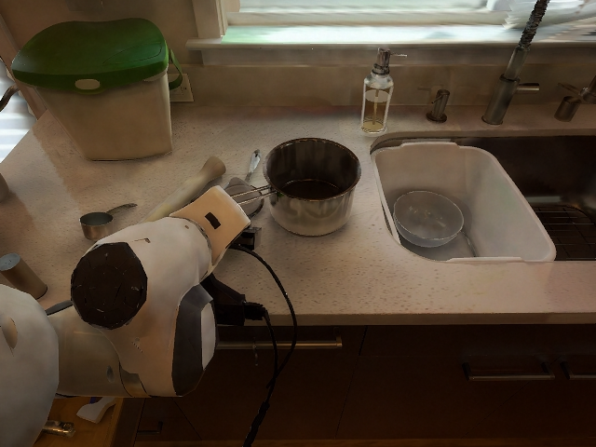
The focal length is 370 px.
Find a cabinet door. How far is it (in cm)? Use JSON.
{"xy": [403, 383], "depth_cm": 83.4}
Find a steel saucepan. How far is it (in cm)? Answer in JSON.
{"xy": [293, 169], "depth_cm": 75.0}
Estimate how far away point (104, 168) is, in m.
0.82
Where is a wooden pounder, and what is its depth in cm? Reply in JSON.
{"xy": [216, 167], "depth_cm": 76.3}
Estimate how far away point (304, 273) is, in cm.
62.5
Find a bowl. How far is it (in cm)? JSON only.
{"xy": [415, 223], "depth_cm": 99.4}
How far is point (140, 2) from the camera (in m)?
0.83
